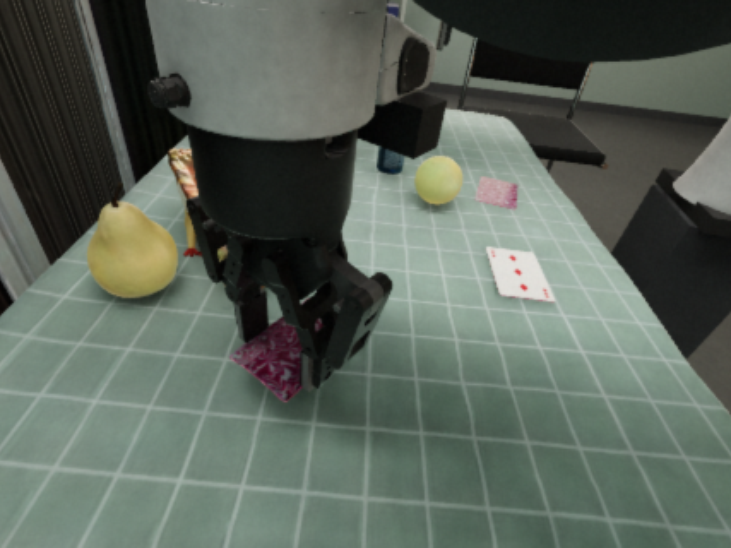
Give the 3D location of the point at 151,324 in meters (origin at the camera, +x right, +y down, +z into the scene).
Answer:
(-0.180, 0.042, 0.336)

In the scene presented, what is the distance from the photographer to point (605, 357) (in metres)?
0.37

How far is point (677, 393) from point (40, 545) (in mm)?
452

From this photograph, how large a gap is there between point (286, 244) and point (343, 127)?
69mm

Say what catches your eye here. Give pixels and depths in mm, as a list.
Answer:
- playing card [529, 281]: 437 mm
- yellow pear [120, 252]: 320 mm
- yellow ball [430, 175]: 516 mm

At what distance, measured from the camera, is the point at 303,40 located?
126 millimetres

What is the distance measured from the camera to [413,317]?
0.38 meters

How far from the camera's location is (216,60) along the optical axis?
127mm

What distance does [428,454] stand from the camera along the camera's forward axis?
0.906 feet

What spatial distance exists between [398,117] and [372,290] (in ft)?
0.29

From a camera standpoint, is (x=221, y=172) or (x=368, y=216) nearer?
(x=221, y=172)

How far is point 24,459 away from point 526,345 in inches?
14.84

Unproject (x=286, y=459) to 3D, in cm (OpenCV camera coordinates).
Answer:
(-5.1, 12.1, 26.2)

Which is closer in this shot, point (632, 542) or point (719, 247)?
point (632, 542)

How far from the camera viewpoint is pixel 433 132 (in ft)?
0.70

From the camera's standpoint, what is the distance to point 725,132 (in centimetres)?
58.0

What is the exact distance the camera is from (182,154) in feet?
1.37

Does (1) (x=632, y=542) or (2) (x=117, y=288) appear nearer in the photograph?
(1) (x=632, y=542)
